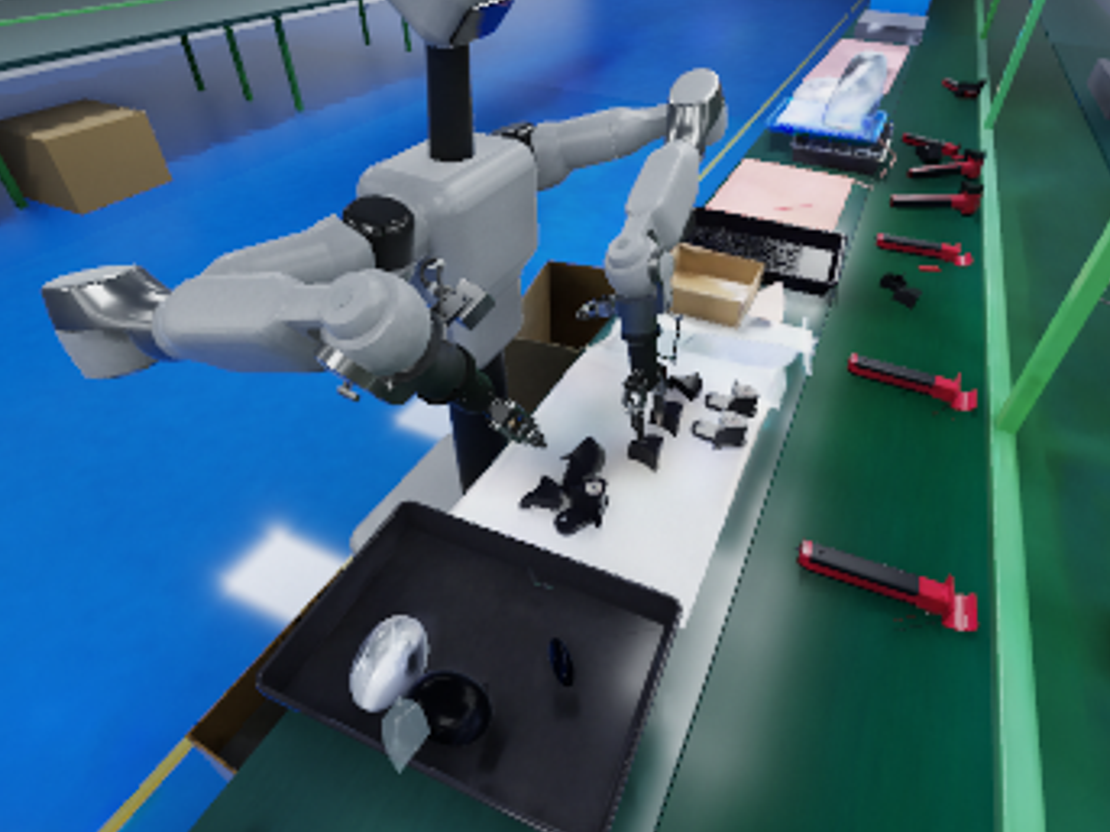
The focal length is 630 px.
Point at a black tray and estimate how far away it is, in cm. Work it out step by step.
Pixel: (551, 739)
Edges: (336, 579), (643, 732)
Apparent size = √((643 - 336)² + (732 - 579)²) = 343 px
Real size ≈ 45.8 cm
Distance = focal length × real size / apparent size = 630 × 45.8 / 343 = 84.1 cm
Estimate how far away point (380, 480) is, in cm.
206.6
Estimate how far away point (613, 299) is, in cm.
102.2
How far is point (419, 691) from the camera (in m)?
0.77
